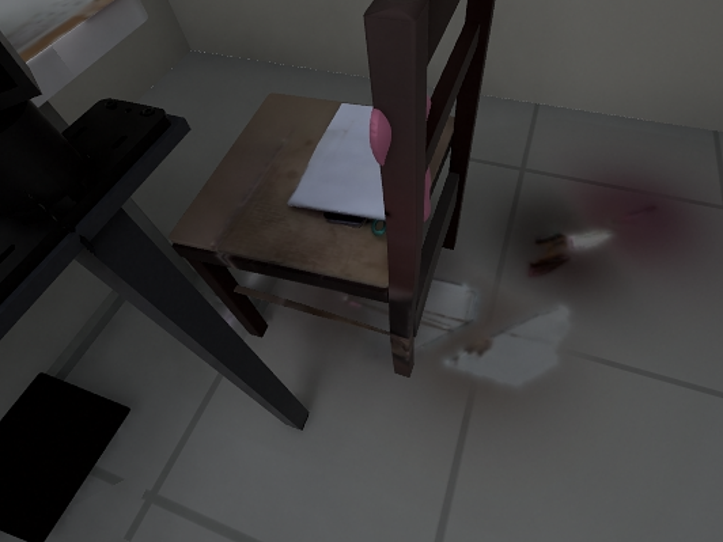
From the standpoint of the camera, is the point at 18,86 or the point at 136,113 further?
the point at 136,113

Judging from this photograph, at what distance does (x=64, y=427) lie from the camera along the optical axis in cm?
93.6

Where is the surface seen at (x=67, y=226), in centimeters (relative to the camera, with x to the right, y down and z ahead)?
(-19.8, -3.1, 28.3)

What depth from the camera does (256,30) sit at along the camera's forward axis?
166.8cm

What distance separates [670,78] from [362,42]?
107.7cm

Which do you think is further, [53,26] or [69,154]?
[53,26]

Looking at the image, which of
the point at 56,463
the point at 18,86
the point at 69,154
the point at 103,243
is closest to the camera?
the point at 18,86

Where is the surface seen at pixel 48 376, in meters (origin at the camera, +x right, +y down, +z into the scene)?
(-0.722, 0.245, 0.979)

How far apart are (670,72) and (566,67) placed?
315 millimetres

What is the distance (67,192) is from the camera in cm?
28.1

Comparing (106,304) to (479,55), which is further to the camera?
(106,304)

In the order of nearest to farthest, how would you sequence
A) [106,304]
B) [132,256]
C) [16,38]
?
[132,256] → [16,38] → [106,304]

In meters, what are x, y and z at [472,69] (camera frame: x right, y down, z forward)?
(0.199, -0.357, 0.687)

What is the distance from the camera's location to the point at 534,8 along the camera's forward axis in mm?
1210

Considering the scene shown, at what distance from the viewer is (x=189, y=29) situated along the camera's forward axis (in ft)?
5.88

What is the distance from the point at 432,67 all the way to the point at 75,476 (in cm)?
162.3

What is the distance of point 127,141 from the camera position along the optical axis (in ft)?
1.04

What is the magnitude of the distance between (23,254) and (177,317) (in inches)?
6.98

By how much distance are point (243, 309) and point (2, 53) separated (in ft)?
2.44

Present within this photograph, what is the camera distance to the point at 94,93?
1537mm

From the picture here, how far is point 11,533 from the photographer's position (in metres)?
0.84

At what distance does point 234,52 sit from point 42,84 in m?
1.58

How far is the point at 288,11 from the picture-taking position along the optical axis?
154.2cm
